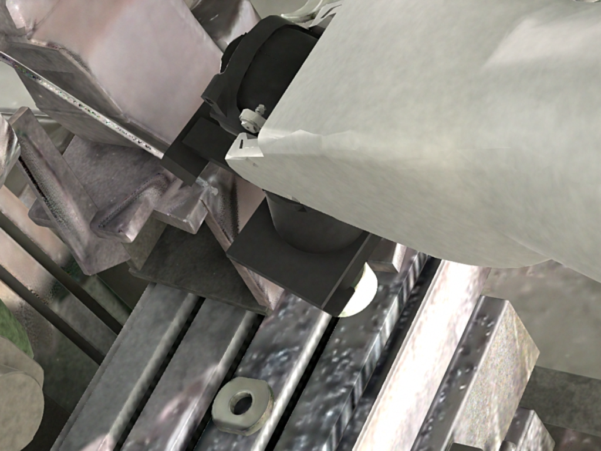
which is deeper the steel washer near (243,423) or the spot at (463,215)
The steel washer near (243,423).
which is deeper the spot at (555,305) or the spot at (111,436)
The spot at (555,305).
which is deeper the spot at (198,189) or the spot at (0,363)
The spot at (198,189).
